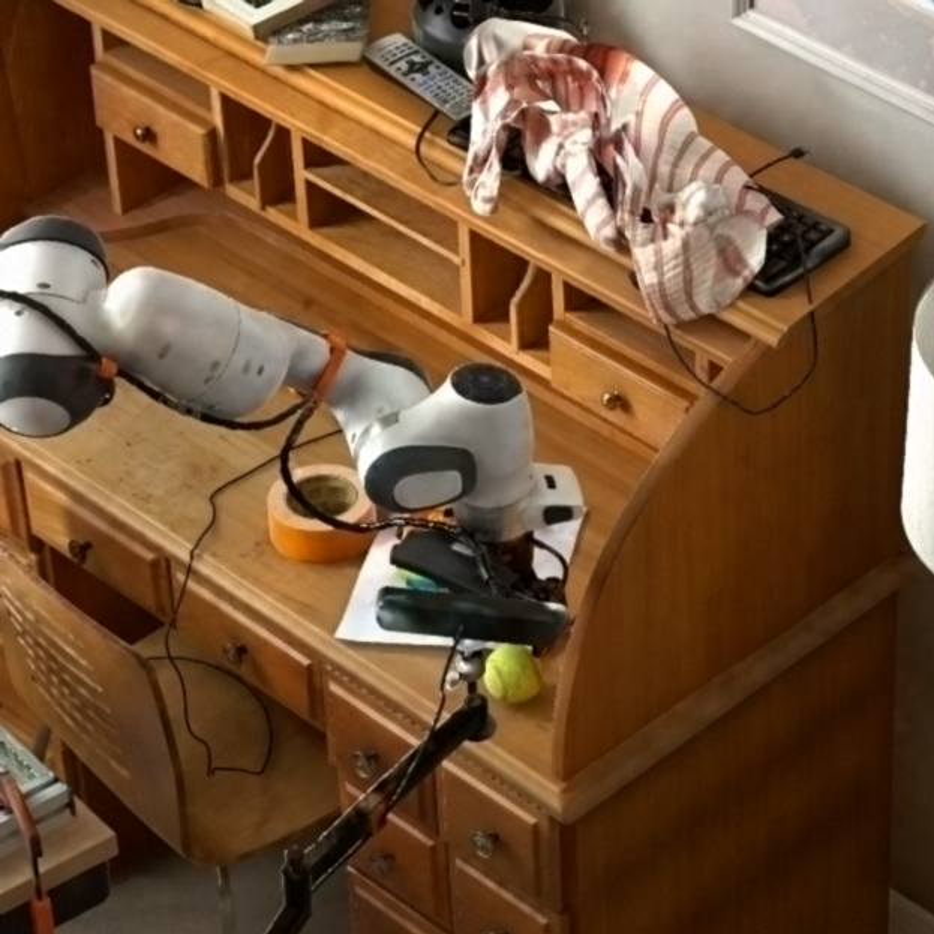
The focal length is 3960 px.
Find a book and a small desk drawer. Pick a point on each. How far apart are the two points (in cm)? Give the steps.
Book: pixel (333, 30), depth ≈ 432.9 cm
Small desk drawer: pixel (162, 126), depth ≈ 463.0 cm
Offset across the image ≈ 22.9 cm
Depth offset = 463.0 - 432.9 = 30.1 cm
Distance = √(offset across the image² + depth offset²) = √(22.9² + 30.1²) = 37.8 cm
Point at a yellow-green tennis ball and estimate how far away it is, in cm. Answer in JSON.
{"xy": [502, 673], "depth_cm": 411.1}
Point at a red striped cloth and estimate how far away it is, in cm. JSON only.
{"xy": [664, 174], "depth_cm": 403.6}
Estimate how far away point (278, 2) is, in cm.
434.9
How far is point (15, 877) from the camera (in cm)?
397.4
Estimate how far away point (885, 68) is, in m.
4.022
